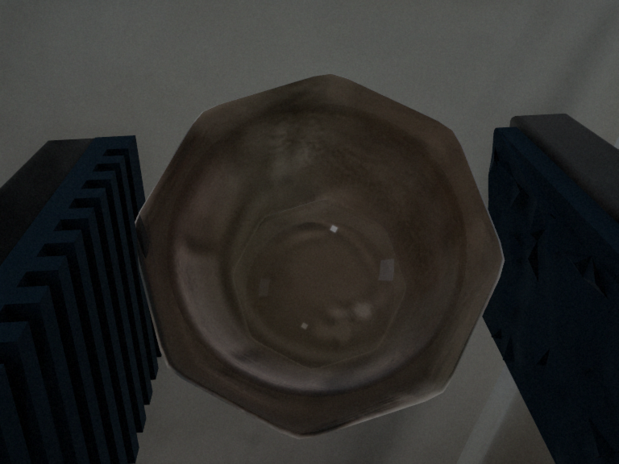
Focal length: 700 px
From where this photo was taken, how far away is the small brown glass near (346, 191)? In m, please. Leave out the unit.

0.083

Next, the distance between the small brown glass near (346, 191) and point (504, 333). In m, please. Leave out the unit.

0.025

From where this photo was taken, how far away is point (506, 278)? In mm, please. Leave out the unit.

70

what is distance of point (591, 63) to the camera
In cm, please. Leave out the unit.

16.6

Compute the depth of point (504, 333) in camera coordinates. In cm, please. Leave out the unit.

7.0

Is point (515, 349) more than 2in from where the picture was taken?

yes

